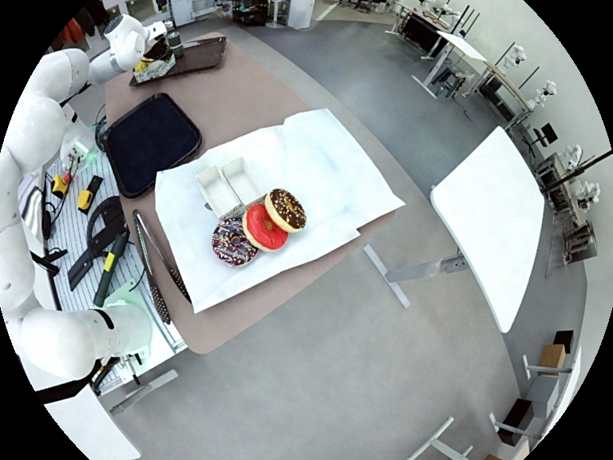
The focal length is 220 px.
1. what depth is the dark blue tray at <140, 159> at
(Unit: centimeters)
44.7 centimetres
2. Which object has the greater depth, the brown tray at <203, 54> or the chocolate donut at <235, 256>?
the brown tray
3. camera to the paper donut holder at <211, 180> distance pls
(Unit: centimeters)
45.5 centimetres
